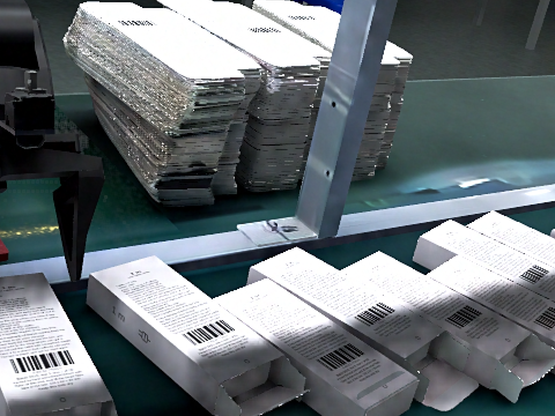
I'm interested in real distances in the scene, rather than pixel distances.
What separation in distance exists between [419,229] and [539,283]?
15.6 centimetres

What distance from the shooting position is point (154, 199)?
0.860 metres

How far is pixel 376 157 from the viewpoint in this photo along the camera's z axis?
3.291ft

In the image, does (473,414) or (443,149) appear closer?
(473,414)

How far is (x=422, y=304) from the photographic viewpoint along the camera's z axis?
73.3 cm

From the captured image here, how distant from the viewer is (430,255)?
84.7 cm

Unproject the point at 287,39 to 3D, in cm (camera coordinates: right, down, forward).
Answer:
(1.0, -17.7, 93.3)

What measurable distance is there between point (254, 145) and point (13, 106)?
0.392 metres

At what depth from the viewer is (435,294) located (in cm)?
75.3

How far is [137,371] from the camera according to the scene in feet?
2.077

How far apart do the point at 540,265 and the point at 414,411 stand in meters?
0.259

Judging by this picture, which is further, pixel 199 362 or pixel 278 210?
pixel 278 210

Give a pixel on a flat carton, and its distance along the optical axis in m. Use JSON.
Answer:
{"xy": [164, 29], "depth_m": 0.893}

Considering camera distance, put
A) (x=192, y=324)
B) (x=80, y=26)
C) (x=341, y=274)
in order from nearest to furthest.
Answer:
(x=192, y=324)
(x=341, y=274)
(x=80, y=26)

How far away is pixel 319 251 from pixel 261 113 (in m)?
0.146

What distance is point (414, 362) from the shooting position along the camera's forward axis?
697 millimetres

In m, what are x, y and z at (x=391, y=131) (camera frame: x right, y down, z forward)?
(0.131, -0.089, 1.025)

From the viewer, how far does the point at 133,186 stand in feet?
2.914
